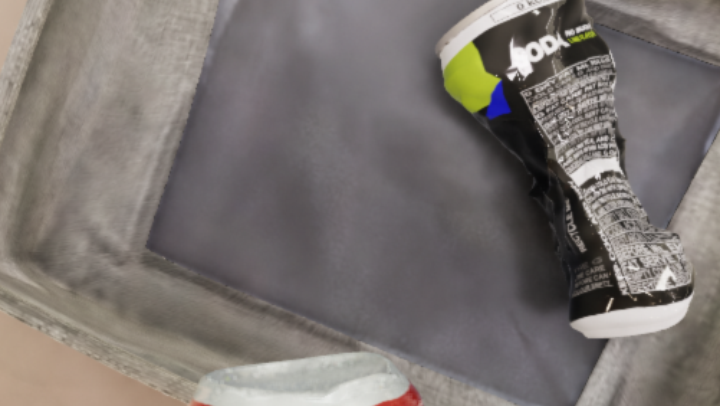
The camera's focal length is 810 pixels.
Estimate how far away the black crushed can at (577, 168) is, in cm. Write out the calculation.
True span ≈ 12.8 cm
Opposite edges: (493, 0), (658, 331)
Apparent span = √((658 - 493)² + (331 - 0)²) = 370 px
Depth = focal length · true span / apparent span = 810 · 12.8 / 370 = 28.0 cm
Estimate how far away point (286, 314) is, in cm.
34.0
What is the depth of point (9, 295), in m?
0.25
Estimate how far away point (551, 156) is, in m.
0.28
